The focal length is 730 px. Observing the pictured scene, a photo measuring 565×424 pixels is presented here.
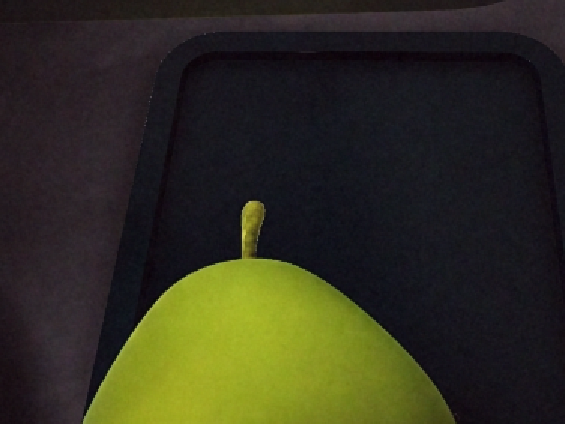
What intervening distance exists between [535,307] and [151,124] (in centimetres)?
15.5

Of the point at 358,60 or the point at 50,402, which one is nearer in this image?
the point at 50,402

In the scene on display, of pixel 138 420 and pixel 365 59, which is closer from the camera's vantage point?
pixel 138 420

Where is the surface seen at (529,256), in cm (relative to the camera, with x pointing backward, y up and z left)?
(-24.4, -1.5, -8.3)

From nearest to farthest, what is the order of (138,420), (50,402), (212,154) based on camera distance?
(138,420)
(50,402)
(212,154)

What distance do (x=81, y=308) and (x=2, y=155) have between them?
0.080m

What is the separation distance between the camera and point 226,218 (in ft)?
0.854

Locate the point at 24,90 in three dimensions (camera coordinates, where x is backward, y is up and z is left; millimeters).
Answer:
(-307, 51, 109)

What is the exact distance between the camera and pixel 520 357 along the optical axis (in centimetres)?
22.6

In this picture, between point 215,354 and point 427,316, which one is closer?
point 215,354

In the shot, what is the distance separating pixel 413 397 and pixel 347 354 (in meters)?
0.013

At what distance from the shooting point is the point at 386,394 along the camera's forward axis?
4.61 inches

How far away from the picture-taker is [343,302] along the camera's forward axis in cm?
13.6

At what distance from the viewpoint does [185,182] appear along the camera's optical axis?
0.270 meters

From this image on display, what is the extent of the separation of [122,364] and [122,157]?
16.6 cm

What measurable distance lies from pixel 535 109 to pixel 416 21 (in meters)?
0.067

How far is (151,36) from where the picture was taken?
1.044 ft

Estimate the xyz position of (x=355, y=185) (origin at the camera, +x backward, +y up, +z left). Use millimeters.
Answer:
(-264, 10, -26)

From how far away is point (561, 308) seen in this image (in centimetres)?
23.3

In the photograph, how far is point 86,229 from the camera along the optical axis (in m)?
0.269

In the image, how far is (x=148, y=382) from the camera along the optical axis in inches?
4.72

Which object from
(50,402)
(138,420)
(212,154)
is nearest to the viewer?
(138,420)

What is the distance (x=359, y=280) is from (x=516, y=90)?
0.102m
